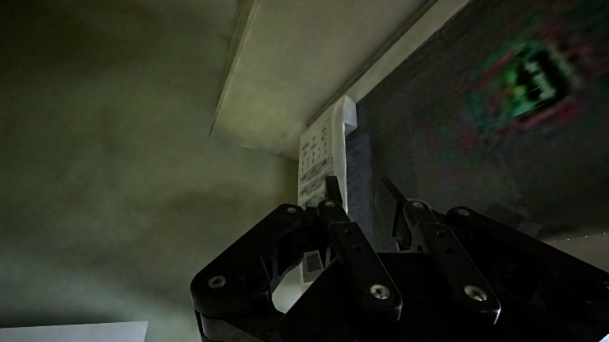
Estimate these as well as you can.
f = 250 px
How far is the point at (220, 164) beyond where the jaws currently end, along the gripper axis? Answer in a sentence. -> Along the tool axis, the point at (220, 164) sits beyond the tool tip by 12 in.
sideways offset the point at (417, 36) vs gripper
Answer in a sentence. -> Seen from the wrist camera, the point at (417, 36) is offset from the fingertips by 3 in right.
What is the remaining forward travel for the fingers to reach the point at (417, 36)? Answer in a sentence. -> Along the tool axis, the point at (417, 36) sits beyond the tool tip by 6 in.
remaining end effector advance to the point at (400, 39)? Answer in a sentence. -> Moving straight along its axis, the tool tip reaches the level of the point at (400, 39) after 7 in.
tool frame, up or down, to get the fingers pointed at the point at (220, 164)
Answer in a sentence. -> In the gripper frame, the vertical direction toward the point at (220, 164) is down.
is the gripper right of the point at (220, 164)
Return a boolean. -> true
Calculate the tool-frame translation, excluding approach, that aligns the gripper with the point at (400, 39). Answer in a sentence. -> Aligning the claw with the point at (400, 39) in the tool frame takes 3 in right and 4 in up.
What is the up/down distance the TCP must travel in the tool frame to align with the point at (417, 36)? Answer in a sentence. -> Measured in the wrist cam image, the point at (417, 36)'s vertical distance from the end effector's aim line is 4 in up.
